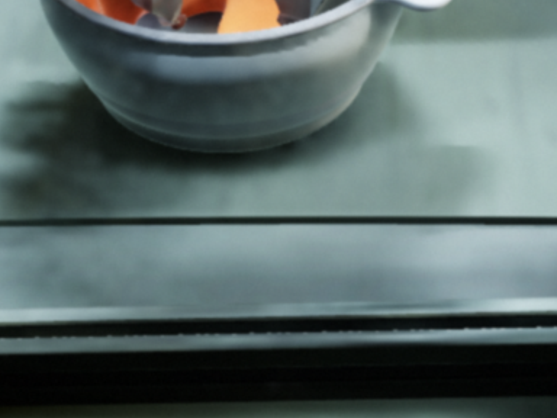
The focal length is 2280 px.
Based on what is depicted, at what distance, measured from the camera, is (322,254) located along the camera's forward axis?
26.93 inches

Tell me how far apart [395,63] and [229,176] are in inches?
3.21

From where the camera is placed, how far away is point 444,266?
2.223ft

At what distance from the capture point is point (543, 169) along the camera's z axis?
27.99 inches

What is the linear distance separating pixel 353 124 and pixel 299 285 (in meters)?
0.08

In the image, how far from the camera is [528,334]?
2.042ft

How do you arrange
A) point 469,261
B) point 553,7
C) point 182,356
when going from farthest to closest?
1. point 553,7
2. point 469,261
3. point 182,356

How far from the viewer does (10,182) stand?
0.71 m

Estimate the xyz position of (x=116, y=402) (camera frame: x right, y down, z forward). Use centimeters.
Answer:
(-4.5, 5.4, 63.4)

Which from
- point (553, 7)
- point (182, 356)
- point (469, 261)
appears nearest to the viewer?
point (182, 356)

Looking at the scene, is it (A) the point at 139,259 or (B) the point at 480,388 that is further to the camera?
(A) the point at 139,259

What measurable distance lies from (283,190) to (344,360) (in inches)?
3.78

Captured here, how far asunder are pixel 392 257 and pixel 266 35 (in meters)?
0.08

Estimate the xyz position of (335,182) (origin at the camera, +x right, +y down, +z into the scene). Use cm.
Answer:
(1.8, -0.8, 70.9)

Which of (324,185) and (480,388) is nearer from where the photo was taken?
(480,388)

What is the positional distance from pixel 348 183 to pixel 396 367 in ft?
0.30

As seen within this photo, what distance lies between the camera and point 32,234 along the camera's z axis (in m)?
0.70

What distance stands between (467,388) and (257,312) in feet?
0.20

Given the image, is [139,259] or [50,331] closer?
[50,331]

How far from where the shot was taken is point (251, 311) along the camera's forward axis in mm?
634

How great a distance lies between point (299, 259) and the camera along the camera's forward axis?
68.3 cm

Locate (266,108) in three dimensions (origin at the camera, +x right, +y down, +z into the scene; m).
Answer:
(-0.004, -0.031, 0.697)

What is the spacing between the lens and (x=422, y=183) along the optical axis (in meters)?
0.71
